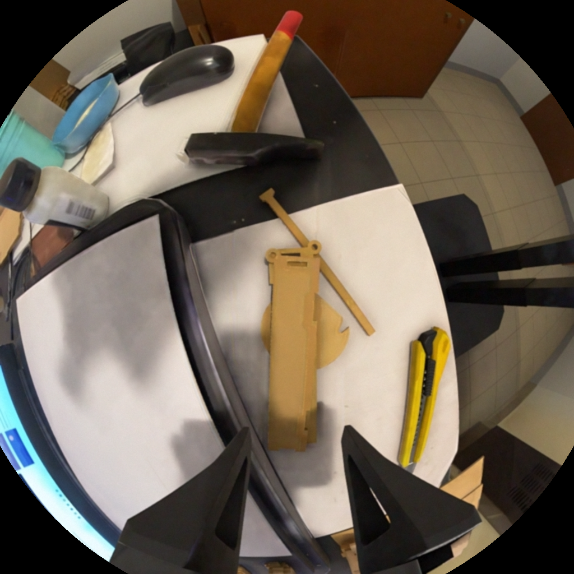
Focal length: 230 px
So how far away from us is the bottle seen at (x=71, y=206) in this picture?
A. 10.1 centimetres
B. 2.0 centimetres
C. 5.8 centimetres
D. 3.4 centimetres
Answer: A
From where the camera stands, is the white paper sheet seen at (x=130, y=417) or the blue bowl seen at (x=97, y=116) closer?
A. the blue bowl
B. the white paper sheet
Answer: B
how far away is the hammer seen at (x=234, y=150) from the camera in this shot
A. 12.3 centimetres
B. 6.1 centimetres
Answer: A
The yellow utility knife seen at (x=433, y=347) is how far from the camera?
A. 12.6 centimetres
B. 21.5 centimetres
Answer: A
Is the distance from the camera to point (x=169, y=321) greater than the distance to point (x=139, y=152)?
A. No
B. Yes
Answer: A
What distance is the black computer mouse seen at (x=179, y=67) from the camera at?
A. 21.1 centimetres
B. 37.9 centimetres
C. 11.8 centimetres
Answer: C
